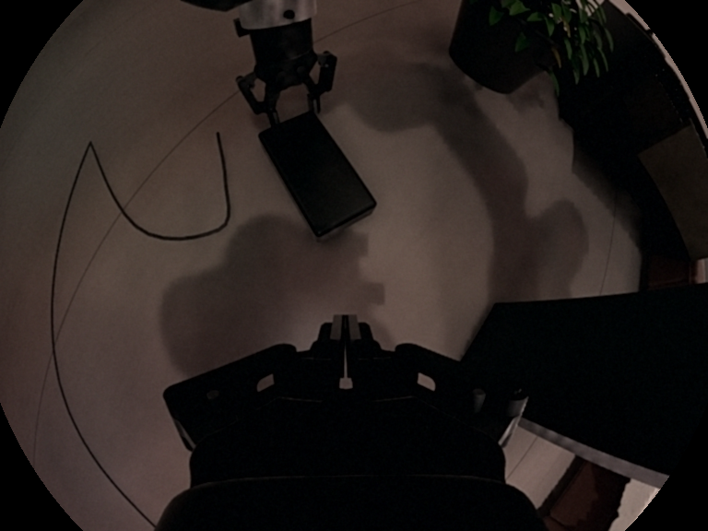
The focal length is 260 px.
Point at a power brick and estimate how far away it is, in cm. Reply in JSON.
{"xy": [309, 164], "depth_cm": 31.8}
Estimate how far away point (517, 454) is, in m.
0.336
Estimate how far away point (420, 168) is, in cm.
38.5
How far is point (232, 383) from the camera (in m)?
0.077
